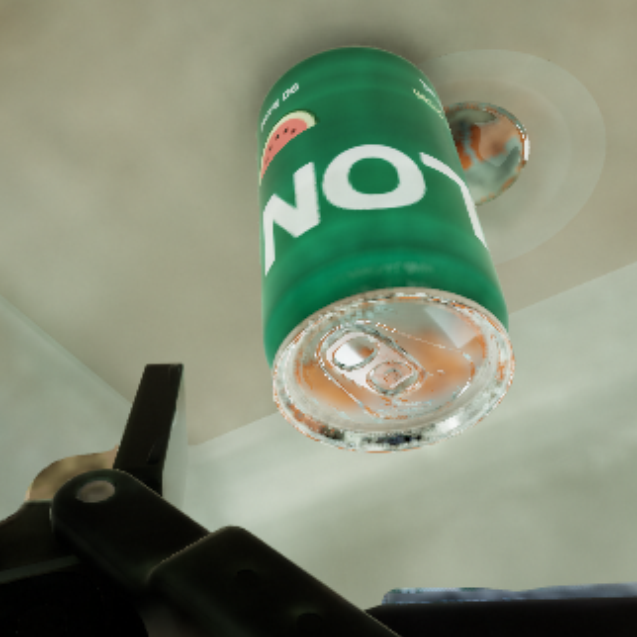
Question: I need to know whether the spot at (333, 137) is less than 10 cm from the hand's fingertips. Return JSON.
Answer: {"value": true}

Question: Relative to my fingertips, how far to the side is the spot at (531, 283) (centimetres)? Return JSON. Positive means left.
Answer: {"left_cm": -7.2}

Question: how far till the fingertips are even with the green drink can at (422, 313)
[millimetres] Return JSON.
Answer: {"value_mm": 14}

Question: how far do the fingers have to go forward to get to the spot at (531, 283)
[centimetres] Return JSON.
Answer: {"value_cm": 14.6}

